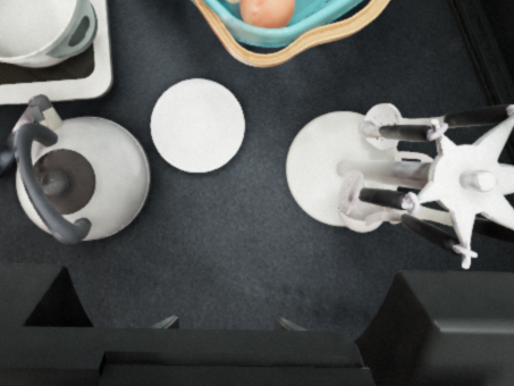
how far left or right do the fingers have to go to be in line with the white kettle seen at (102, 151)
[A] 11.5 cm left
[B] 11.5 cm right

A

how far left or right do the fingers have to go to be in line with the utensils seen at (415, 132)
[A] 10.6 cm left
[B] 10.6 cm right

B

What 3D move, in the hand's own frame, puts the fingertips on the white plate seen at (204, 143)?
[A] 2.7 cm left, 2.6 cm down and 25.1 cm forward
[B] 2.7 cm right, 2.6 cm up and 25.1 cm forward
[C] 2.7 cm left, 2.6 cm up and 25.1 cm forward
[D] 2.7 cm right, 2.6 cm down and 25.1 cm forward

A

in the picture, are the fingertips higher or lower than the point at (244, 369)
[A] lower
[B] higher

B

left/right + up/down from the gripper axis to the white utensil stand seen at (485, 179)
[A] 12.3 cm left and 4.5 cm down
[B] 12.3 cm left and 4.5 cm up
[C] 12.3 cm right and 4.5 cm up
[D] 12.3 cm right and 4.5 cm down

C

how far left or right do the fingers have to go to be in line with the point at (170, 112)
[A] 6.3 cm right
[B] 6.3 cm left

B

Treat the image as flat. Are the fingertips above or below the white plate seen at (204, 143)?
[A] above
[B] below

B

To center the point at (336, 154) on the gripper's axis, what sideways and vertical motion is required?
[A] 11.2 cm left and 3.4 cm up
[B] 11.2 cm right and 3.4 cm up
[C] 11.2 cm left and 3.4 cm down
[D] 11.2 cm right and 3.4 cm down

D

